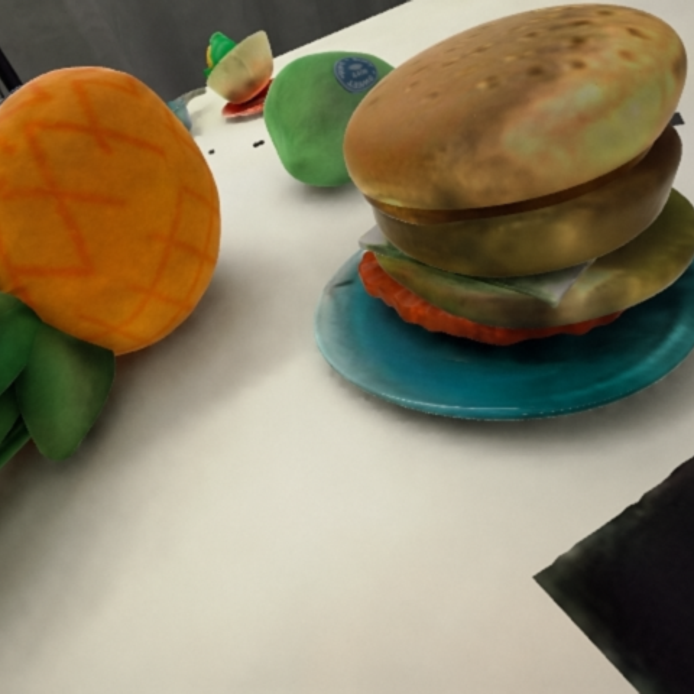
> How long is the pale bowl at (247, 75), as best you can tell, in centimetres?
7.2
> Of the toy hamburger at (568, 236) and the large orange fruit, which lies nearer to the camera?
toy hamburger
